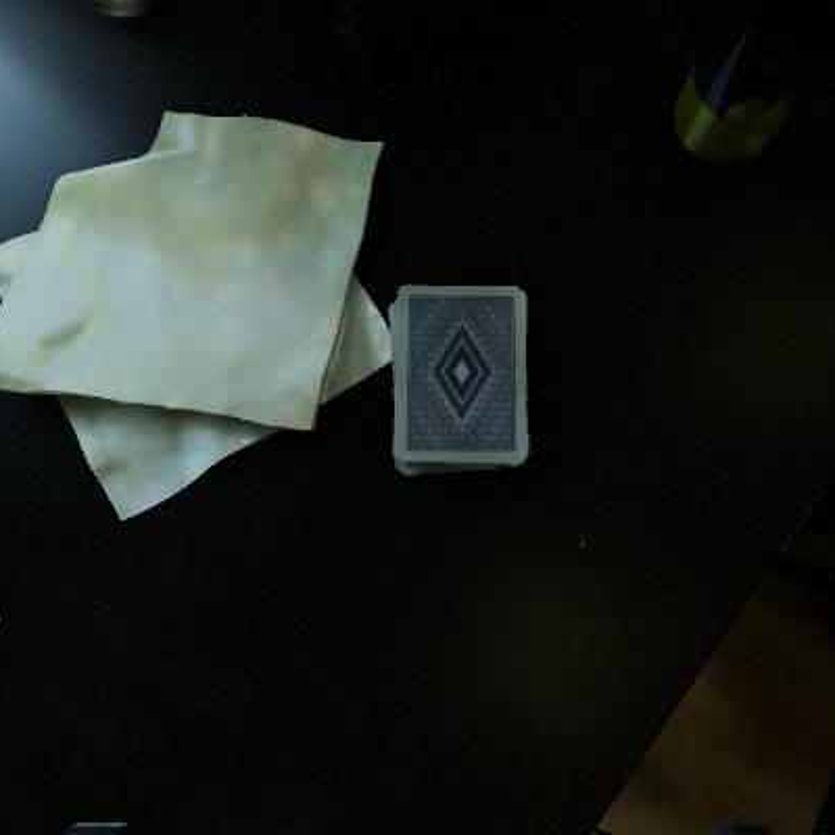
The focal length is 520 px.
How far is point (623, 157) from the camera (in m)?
0.29
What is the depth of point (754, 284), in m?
0.28
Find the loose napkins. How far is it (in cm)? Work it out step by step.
Pixel: (178, 274)
Opposite edges: (35, 233), (346, 299)
Apparent size = √((346 - 35)² + (299 - 233)²) = 318 px
Physical size ≈ 17.1 cm
Depth = focal length · physical size / apparent size = 520 · 17.1 / 318 = 28.0 cm
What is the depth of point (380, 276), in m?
0.28
